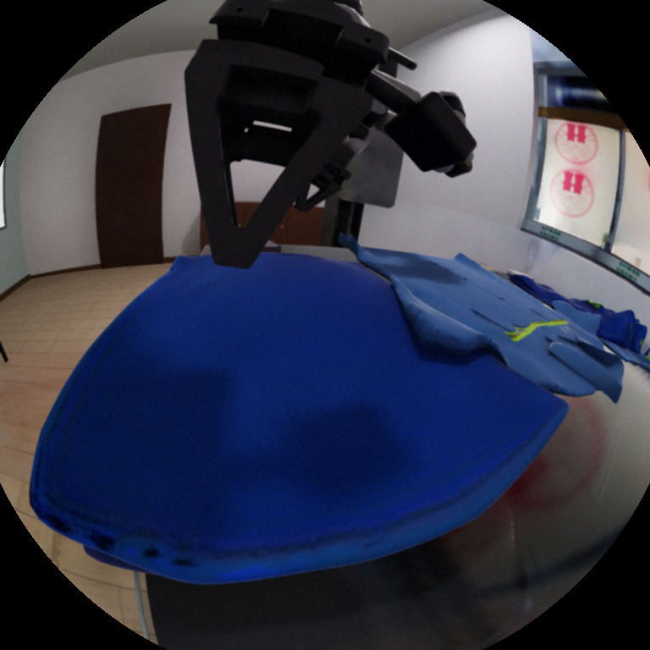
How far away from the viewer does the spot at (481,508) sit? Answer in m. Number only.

0.066

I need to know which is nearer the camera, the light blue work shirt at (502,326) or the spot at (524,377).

spot at (524,377)

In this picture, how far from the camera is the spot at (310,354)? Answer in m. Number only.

0.163

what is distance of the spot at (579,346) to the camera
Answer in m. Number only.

0.315

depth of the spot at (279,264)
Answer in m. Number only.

0.307

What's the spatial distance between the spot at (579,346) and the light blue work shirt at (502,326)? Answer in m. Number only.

0.261

